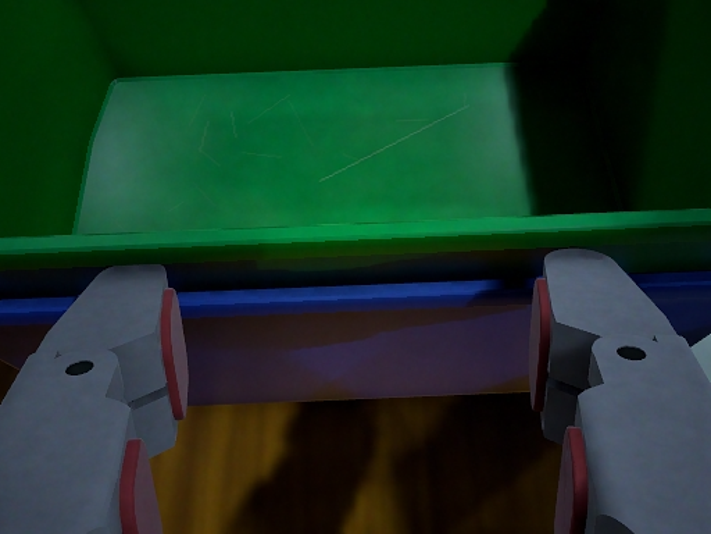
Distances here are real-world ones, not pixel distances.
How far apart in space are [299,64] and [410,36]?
6.5 cm

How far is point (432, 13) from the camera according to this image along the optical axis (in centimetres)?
38.0

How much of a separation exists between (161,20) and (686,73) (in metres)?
0.261

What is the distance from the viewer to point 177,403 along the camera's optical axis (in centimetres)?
18.0

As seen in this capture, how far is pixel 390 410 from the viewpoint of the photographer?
352mm

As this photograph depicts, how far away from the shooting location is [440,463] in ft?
1.109

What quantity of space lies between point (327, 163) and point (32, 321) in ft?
0.616

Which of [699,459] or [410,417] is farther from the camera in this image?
[410,417]

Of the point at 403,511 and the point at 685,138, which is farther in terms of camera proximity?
the point at 403,511

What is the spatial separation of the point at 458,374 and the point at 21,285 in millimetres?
187

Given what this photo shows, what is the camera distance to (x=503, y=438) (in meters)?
0.344

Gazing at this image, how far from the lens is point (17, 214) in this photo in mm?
314

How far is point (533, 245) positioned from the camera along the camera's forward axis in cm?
19.8

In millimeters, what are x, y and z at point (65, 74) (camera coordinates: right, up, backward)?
(-150, 100, -365)

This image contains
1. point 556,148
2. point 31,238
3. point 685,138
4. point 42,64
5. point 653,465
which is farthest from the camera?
point 556,148

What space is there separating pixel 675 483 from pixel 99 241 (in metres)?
0.152

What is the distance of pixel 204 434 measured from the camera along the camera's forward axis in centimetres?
34.6

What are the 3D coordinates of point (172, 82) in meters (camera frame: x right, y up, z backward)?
(-0.106, 0.106, -0.407)

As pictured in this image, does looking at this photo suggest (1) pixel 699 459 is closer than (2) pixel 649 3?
Yes

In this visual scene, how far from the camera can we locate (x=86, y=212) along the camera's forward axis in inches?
14.32

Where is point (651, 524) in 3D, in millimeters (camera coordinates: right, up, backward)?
(45, -39, -107)

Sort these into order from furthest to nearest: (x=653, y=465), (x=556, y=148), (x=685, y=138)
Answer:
(x=556, y=148) → (x=685, y=138) → (x=653, y=465)

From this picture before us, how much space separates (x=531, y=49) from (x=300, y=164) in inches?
5.89
